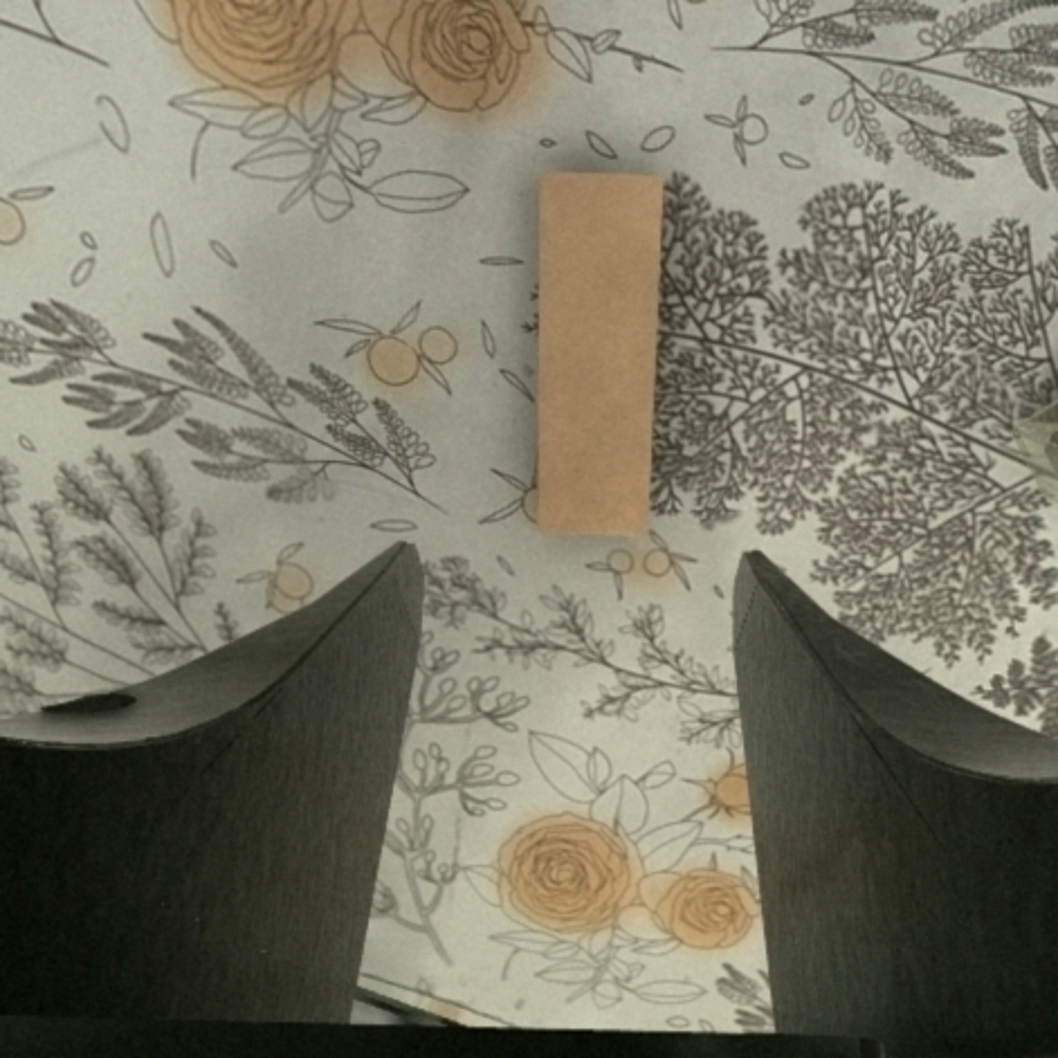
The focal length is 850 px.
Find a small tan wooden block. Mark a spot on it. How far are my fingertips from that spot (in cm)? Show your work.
Where the fingertips would meet: at (578, 532), depth ≈ 14.3 cm
Small tan wooden block: at (580, 344), depth ≈ 18.0 cm
Ahead = object depth - fingertip depth = 18.0 - 14.3 = 3.7 cm
Right of the fingertips ≈ -0.1 cm
Down from the fingertips ≈ -4.1 cm
Distance = sqrt(ahead^2 + right^2 + down^2) = sqrt(3.7^2 + (-0.1)^2 + (-4.1)^2) = 5.5 cm
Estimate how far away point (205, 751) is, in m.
0.070
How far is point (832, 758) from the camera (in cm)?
8.9
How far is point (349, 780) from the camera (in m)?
0.111
